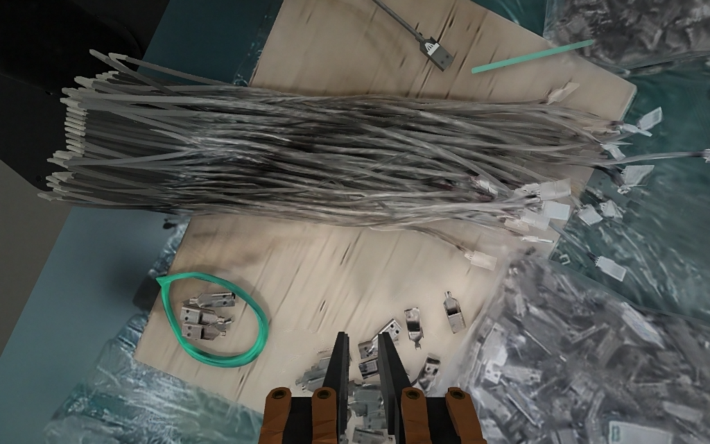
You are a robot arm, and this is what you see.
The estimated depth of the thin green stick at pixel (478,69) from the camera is 24 cm.
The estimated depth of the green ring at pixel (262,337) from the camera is 25 cm.
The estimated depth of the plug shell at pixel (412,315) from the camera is 25 cm.
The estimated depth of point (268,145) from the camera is 22 cm.
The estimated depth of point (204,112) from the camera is 21 cm.
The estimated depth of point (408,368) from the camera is 26 cm.
